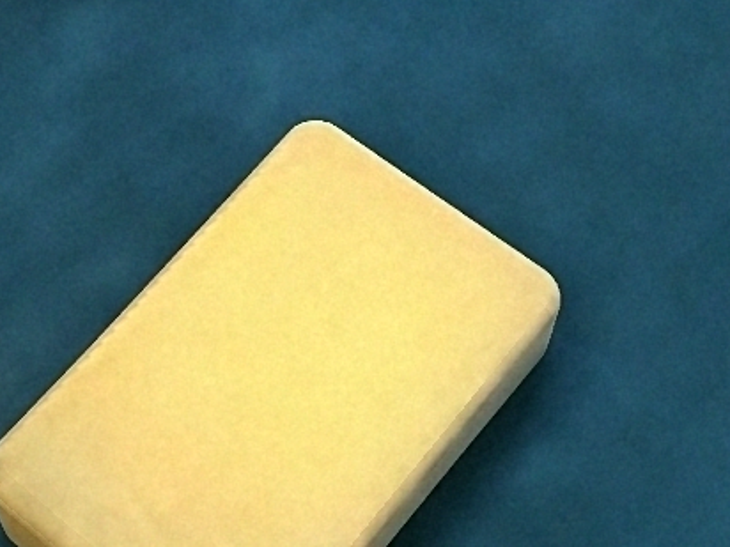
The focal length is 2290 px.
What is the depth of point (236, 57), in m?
0.550
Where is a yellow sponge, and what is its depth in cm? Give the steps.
Location: (326, 259)
Endpoints: (148, 284), (405, 523)
Size in pixels = √((405 - 148)² + (523 - 284)²) = 351 px
Real size ≈ 7.3 cm
Distance from the camera = focal length × real size / size in pixels = 2290 × 7.3 / 351 = 47.6 cm
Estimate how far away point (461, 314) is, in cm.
47.9
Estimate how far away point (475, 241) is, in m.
0.487
